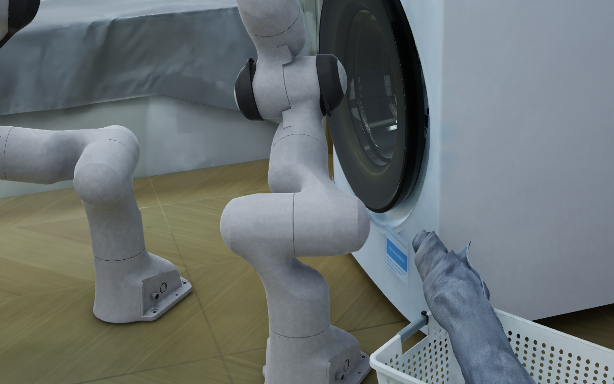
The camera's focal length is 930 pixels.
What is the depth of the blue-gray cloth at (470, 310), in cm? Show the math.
Actual size ≈ 8.6 cm
Endpoints: (439, 325), (489, 302)
Size in the image = √((489 - 439)² + (325 - 302)²) = 55 px
Depth = focal length × actual size / size in the image = 930 × 8.6 / 55 = 145.4 cm
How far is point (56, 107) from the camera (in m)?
2.548
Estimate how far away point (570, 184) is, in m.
1.758
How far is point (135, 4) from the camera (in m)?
2.697
